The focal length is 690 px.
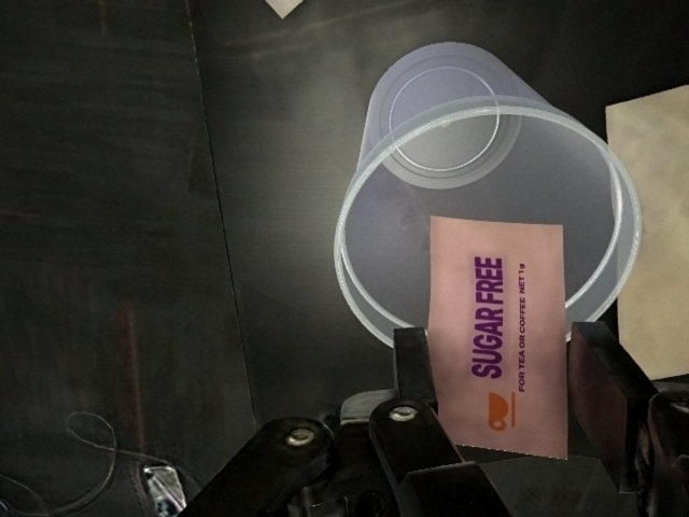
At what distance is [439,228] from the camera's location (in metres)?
0.188

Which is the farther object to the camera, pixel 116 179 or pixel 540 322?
pixel 116 179

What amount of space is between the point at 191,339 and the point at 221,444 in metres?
0.356

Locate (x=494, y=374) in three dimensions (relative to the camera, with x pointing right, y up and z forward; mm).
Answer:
(37, -29, 171)

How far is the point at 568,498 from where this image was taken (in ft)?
6.318

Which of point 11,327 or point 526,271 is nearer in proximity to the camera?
point 526,271

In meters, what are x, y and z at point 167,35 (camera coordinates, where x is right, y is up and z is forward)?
(-0.323, 0.408, 1.266)

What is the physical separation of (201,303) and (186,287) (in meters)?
0.053

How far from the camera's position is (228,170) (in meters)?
0.318

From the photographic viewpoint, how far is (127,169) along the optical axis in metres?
1.414

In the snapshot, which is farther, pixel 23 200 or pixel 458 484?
pixel 23 200

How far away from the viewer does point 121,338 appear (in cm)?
165.3

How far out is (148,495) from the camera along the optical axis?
6.424ft

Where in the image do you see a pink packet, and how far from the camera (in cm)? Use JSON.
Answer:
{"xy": [469, 332], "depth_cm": 17.6}

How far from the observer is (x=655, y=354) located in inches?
14.63

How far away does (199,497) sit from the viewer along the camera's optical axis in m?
0.104

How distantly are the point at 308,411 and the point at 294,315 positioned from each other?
0.070 m

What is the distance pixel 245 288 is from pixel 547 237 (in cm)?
19.9
